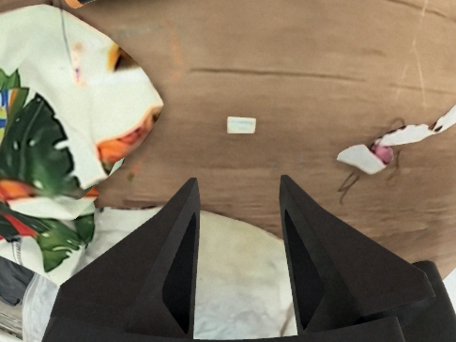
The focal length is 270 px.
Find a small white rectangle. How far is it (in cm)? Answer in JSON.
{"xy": [244, 123], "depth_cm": 15.3}
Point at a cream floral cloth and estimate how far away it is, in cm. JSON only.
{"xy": [46, 103], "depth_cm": 11.8}
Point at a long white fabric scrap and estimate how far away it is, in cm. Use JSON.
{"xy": [382, 154], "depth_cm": 16.6}
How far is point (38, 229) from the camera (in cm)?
14.9
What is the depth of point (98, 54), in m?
0.125
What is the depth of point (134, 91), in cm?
13.6
